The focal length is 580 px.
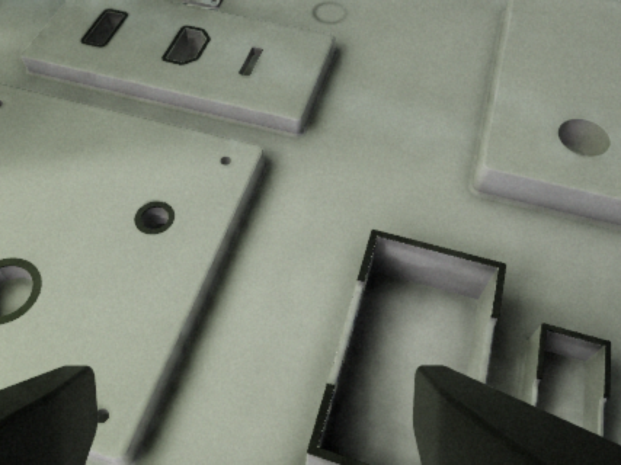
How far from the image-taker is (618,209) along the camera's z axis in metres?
0.19

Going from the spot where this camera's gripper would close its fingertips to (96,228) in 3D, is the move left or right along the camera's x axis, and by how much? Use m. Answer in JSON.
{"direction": "left", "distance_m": 0.059}

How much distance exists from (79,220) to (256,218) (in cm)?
5.7

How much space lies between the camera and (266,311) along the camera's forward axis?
0.580 feet

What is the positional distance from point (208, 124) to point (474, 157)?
0.325 feet

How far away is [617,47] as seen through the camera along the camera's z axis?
226 millimetres

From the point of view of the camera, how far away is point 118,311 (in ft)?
0.54

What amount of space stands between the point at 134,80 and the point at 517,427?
0.20m

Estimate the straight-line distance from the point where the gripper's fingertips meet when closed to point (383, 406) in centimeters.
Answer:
8.3

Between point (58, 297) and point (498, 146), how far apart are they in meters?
0.15

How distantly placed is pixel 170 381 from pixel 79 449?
0.09m

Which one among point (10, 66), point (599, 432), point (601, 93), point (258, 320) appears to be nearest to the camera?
point (599, 432)

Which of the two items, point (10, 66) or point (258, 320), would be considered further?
point (10, 66)

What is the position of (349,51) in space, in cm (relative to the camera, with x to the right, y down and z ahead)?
(1.6, -7.5, 24.3)

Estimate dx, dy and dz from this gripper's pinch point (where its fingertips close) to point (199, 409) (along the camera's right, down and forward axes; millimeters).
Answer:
(-22, 24, 72)

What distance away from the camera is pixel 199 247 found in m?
0.18

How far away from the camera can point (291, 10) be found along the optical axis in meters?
0.26

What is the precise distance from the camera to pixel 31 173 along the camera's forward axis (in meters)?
0.19

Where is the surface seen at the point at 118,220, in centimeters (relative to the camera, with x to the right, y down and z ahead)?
(-6.1, -0.4, 18.3)

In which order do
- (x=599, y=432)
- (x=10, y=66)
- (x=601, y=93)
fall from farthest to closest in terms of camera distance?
(x=10, y=66) → (x=601, y=93) → (x=599, y=432)

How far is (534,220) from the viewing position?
7.80 inches

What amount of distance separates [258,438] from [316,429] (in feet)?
0.08

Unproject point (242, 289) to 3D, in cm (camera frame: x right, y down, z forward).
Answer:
(-2.1, 1.8, 18.1)

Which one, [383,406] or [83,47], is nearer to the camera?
[383,406]

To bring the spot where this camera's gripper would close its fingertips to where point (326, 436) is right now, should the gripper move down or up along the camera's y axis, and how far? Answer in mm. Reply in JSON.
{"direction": "down", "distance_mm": 30}

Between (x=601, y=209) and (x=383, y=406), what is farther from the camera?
(x=601, y=209)

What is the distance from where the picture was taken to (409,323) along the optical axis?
0.577 feet
